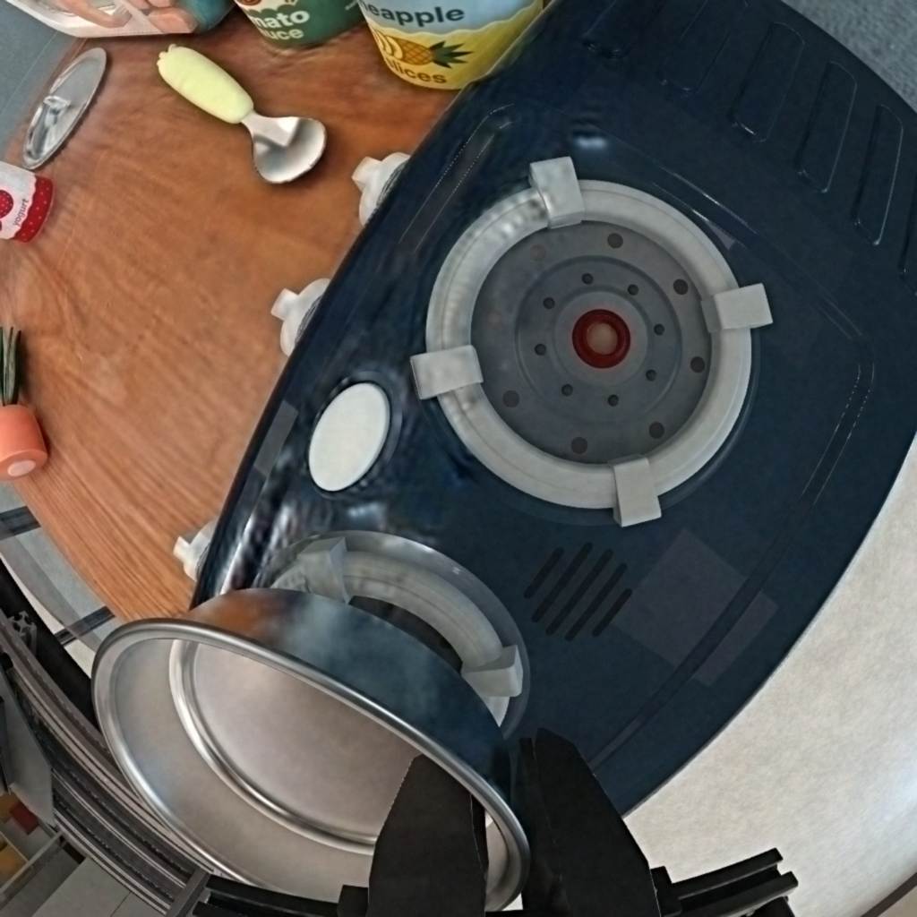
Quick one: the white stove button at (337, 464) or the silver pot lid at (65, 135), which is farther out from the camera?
silver pot lid
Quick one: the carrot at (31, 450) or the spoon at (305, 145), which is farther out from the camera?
carrot
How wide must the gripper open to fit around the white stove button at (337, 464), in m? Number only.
0.017
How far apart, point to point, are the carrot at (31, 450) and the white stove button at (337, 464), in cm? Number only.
20.2
